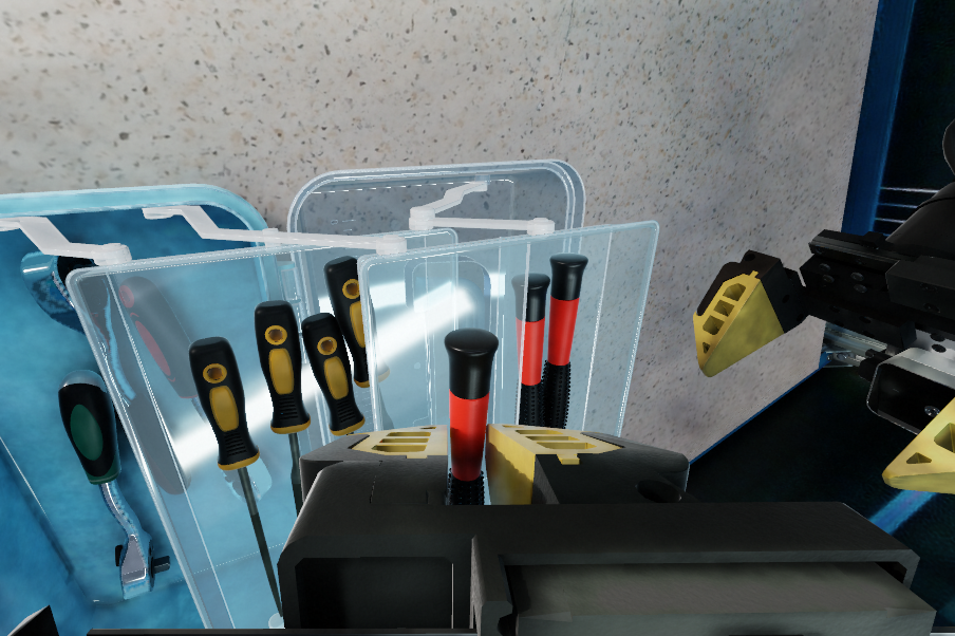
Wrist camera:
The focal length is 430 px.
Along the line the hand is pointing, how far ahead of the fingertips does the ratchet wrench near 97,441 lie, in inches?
2.9
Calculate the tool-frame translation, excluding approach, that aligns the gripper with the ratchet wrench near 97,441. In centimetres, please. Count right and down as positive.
-18.2, 4.1
